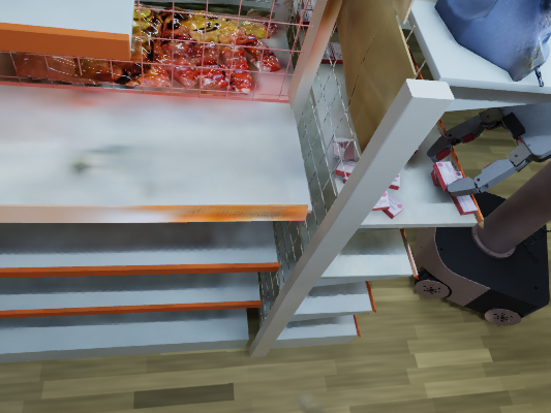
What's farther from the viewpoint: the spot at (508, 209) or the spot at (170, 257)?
spot at (508, 209)

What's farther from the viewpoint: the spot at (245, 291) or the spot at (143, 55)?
spot at (245, 291)

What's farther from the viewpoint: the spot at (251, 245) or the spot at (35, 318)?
spot at (35, 318)

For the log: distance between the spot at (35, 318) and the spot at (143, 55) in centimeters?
99.5

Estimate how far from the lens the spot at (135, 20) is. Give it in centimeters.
107.3

